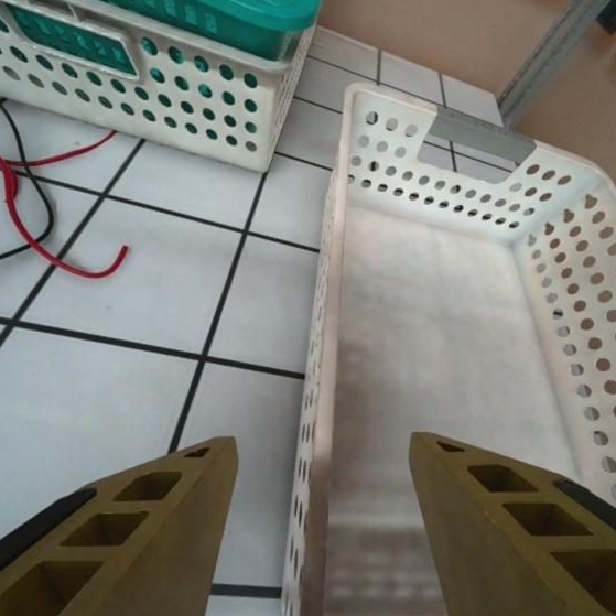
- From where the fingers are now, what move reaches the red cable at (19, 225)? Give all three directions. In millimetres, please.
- Left: 172 mm, up: 64 mm, forward: 94 mm
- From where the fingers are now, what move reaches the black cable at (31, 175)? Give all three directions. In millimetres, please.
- Left: 190 mm, up: 93 mm, forward: 131 mm
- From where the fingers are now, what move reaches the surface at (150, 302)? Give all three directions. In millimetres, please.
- Left: 105 mm, up: 19 mm, forward: 91 mm
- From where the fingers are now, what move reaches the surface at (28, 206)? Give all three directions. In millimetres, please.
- Left: 189 mm, up: 74 mm, forward: 120 mm
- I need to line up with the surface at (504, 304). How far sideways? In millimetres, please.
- Right: 160 mm
